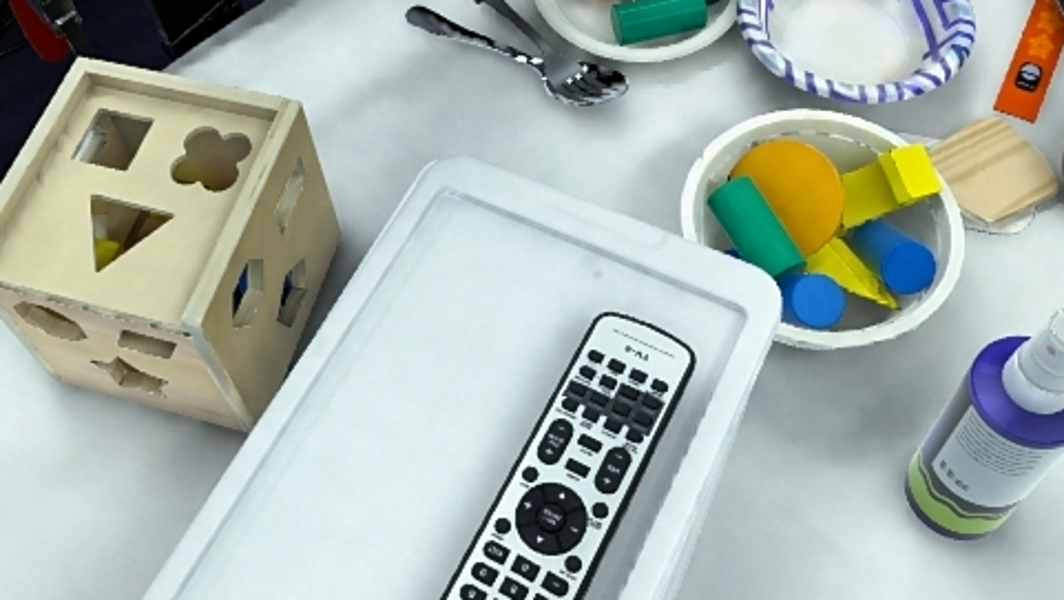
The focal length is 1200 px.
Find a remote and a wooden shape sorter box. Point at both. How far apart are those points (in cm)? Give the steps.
Remote: at (580, 514), depth ≈ 50.0 cm
Wooden shape sorter box: at (76, 317), depth ≈ 62.2 cm
Offset in the image plane ≈ 25.4 cm
Depth offset = 62.2 - 50.0 = 12.2 cm
Straight-line distance = √(offset in the image plane² + depth offset²) = √(25.4² + 12.2²) = 28.2 cm
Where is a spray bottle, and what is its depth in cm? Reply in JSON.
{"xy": [983, 468], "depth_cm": 54.9}
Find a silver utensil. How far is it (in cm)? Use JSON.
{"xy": [562, 67], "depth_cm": 81.6}
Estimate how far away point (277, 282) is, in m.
0.671
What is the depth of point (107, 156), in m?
0.722
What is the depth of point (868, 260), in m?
0.672
